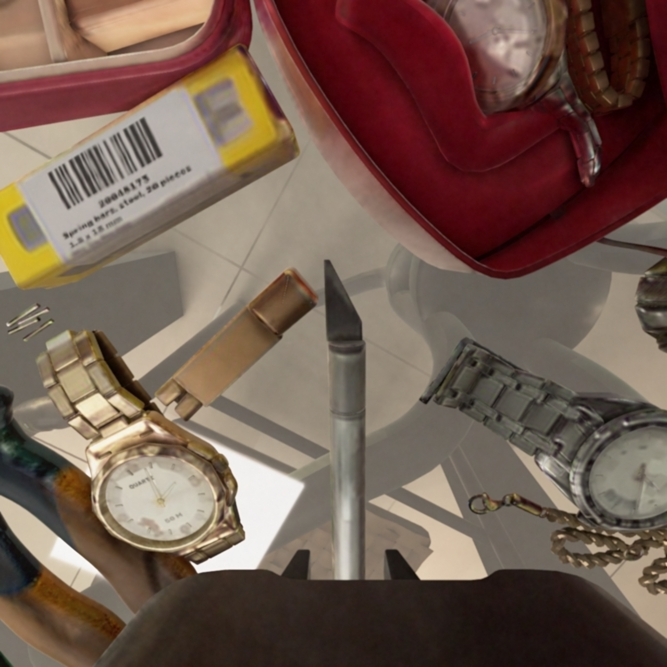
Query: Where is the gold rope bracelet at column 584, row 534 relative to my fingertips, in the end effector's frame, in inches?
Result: Right by 3.6 inches / down by 0.4 inches / forward by 1.0 inches.
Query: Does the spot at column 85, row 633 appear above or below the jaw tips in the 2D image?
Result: Below.
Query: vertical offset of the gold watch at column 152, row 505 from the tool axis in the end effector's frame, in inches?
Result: Up by 0.5 inches.
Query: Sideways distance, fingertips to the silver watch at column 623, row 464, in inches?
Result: Right by 3.5 inches.
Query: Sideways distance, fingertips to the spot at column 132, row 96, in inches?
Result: Left by 2.3 inches.
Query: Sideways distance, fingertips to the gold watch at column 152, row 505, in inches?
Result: Left by 2.6 inches.
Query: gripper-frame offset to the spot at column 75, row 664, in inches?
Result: Left by 4.0 inches / down by 2.2 inches / forward by 0.4 inches.
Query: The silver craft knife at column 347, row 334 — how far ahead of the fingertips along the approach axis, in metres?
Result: 0.022 metres.
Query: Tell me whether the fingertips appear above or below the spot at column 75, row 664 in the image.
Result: Above.
